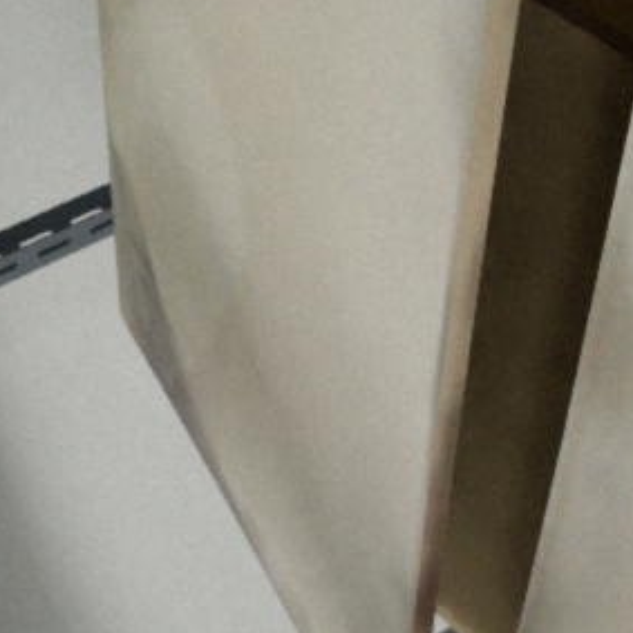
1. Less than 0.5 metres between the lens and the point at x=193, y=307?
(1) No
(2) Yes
(2) Yes
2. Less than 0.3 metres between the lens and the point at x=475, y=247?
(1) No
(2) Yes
(2) Yes
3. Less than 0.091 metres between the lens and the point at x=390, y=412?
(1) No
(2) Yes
(1) No
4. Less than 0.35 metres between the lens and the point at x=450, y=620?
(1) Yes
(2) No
(1) Yes
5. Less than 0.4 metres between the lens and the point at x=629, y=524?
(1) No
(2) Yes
(2) Yes
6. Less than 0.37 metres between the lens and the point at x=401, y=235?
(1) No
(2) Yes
(2) Yes
